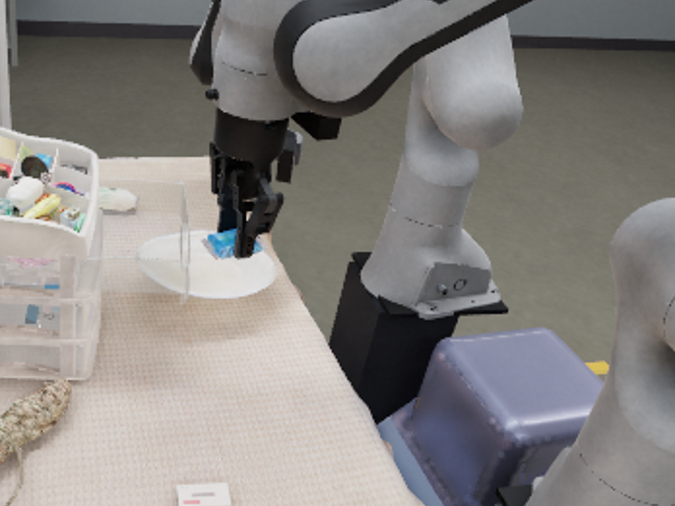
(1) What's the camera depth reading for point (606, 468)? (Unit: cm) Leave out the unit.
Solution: 75.8
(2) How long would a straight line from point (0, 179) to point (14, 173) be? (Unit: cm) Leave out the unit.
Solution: 4.0
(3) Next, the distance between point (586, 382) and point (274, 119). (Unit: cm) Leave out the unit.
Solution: 60.5
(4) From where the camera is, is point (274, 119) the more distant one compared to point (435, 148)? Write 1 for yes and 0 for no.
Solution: 0
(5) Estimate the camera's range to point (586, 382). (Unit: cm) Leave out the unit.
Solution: 108.0
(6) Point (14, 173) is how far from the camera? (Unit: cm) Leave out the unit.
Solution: 88.3
